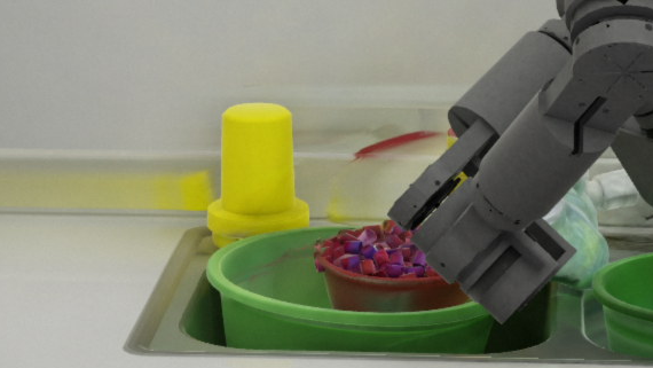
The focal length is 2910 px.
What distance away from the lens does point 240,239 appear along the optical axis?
3.13 m

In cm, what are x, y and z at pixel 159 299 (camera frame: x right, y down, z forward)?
(-17.0, 11.8, 296.0)

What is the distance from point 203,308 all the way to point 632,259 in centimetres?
44.9

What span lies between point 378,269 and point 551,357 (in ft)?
0.92

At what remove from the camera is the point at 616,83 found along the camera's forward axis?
2.32 meters

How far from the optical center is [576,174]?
2.41 metres

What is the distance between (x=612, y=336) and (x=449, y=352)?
163mm

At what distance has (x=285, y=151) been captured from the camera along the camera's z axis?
3134 mm

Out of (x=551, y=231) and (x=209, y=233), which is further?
(x=209, y=233)

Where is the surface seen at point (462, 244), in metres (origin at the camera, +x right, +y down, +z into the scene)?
(0.118, 0.053, 2.525)

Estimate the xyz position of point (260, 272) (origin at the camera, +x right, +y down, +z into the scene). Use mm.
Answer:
(-70, 94, 3090)

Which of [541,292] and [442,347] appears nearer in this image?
[442,347]

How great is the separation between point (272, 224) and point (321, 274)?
3.00 inches

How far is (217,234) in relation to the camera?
315.9cm

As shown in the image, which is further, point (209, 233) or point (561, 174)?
point (209, 233)

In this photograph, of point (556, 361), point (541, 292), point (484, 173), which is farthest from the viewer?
point (541, 292)

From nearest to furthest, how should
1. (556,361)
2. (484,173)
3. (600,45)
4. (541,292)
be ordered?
(600,45)
(484,173)
(556,361)
(541,292)

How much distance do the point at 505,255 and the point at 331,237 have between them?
22.53 inches

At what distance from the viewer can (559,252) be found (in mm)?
2574

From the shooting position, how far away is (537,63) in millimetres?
2595

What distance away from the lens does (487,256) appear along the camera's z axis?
252.9 centimetres

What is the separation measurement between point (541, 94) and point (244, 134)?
0.78 metres

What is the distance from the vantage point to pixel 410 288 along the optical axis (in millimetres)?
2958
